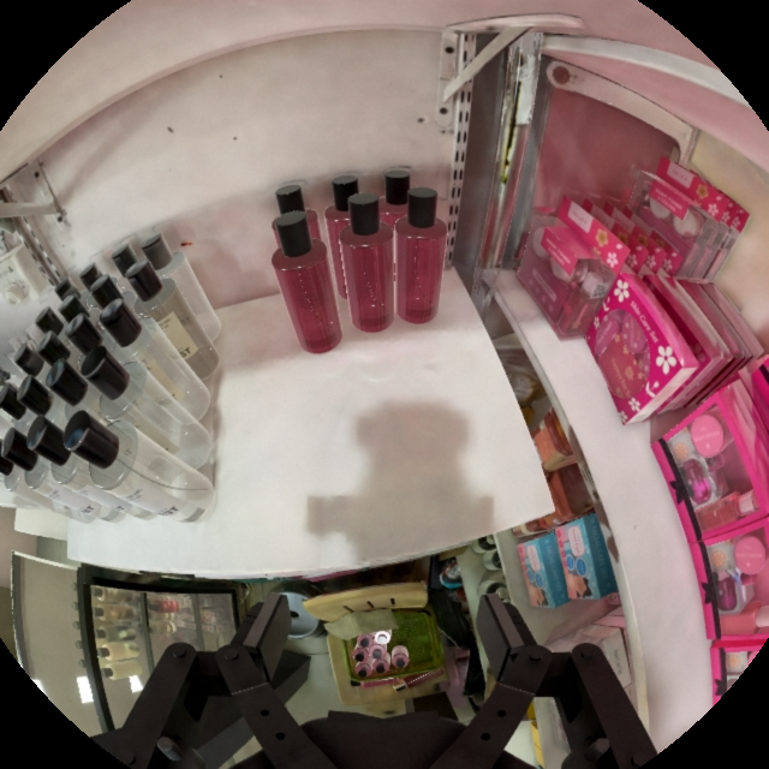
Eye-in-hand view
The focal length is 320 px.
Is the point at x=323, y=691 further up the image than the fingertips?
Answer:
no
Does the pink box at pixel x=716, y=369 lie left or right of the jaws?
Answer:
right
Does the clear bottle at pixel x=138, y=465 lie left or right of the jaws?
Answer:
left
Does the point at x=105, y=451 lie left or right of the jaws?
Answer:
left
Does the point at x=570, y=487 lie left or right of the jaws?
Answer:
right
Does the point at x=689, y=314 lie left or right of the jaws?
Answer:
right
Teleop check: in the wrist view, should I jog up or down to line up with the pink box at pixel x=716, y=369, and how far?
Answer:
up 11.6 cm
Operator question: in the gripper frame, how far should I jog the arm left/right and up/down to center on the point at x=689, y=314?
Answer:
right 35.7 cm, then up 18.1 cm
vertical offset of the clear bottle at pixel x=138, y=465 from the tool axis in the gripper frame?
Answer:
up 4.6 cm
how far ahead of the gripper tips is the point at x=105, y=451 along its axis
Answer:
around 2.6 cm
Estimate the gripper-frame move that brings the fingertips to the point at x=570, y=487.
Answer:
right 29.4 cm, then down 6.8 cm, then forward 30.4 cm
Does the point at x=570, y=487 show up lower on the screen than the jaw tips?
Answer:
no
